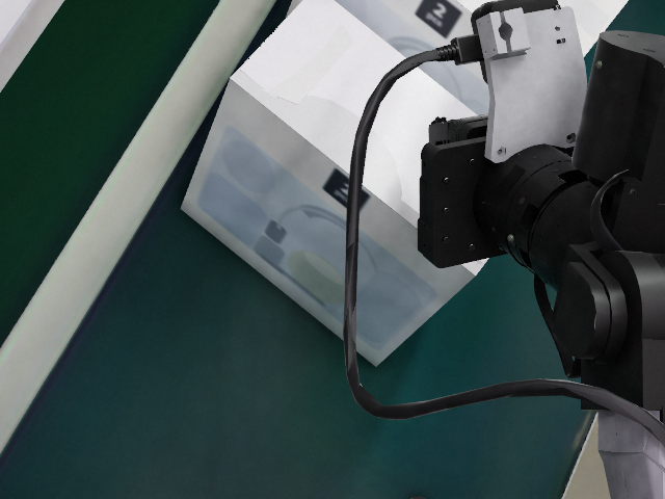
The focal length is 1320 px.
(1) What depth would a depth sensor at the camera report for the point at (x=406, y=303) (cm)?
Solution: 86.1 centimetres
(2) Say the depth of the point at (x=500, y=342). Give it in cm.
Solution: 100.5 centimetres
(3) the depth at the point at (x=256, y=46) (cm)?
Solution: 103.8 centimetres
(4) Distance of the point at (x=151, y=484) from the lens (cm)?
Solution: 90.7 centimetres
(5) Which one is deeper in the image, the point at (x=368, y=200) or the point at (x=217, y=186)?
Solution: the point at (x=217, y=186)
